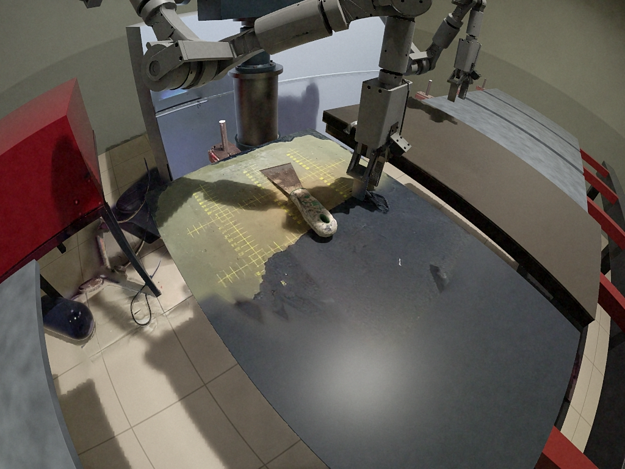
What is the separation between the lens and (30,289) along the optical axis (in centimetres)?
29.1

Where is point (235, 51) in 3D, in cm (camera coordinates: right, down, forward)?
(-10.6, -25.2, 30.7)

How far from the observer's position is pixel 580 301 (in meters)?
0.315

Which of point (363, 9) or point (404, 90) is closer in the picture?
point (363, 9)

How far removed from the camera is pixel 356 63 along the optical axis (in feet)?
4.154

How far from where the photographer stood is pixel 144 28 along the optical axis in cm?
57.9

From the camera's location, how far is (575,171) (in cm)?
78.6

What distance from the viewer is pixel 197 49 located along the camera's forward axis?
0.802 feet

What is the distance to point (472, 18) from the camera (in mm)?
487

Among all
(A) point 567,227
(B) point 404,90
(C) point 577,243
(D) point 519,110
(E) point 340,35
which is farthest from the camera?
(D) point 519,110

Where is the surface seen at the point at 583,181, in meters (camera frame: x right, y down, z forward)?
(1.177, -0.232, 0.745)

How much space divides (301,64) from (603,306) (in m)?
1.443

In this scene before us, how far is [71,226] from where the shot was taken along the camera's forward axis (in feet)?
2.350

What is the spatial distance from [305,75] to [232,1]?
0.746m

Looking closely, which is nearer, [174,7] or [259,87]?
[174,7]

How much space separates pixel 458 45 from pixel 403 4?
546 mm

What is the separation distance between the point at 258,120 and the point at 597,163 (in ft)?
6.988
